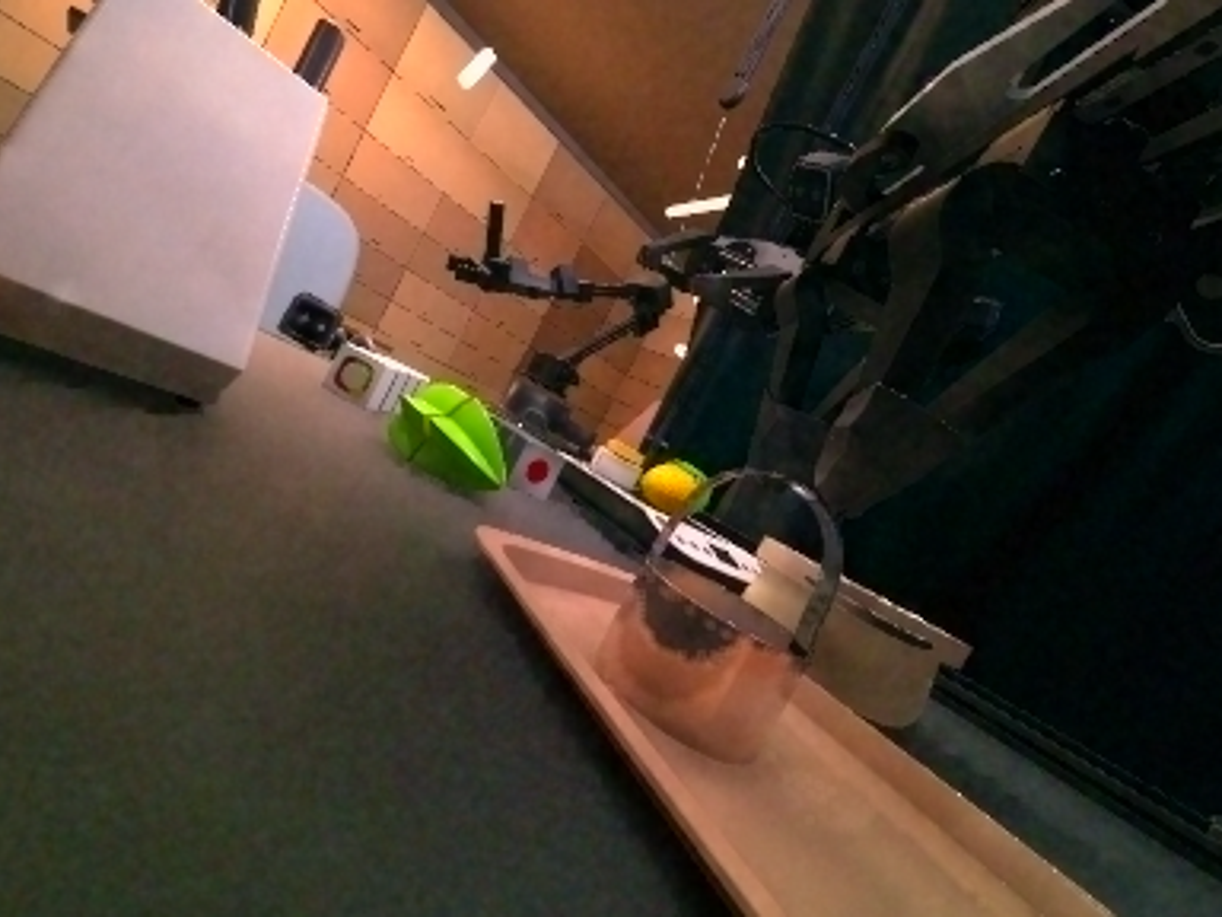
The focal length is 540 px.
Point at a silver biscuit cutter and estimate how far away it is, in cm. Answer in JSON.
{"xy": [688, 679], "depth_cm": 13.7}
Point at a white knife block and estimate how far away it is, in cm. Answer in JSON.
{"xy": [160, 116], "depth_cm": 18.2}
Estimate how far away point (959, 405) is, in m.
0.125
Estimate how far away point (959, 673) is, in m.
0.603
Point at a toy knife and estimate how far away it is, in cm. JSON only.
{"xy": [326, 46], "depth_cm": 24.5}
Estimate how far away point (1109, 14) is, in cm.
13.6
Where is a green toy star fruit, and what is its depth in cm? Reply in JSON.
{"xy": [412, 418], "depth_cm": 29.7}
